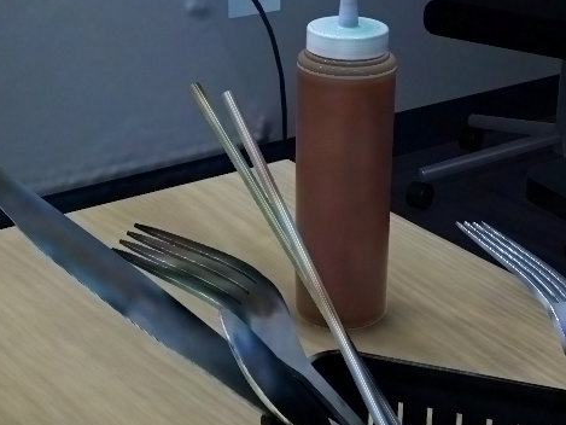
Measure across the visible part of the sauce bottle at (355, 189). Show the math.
Actual span ≈ 4.7 cm
Opposite edges: (295, 188), (390, 190)
Apparent span = √((390 - 295)² + (190 - 188)²) = 95 px
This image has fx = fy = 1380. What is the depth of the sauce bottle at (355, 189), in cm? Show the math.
Depth = focal length · actual span / apparent span = 1380 · 4.7 / 95 = 68.3 cm
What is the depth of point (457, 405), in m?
0.446
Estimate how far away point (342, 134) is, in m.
0.659
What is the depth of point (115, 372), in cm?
65.4
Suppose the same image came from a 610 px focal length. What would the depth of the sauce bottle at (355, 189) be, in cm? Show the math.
Depth = focal length · actual span / apparent span = 610 · 4.7 / 95 = 30.2 cm
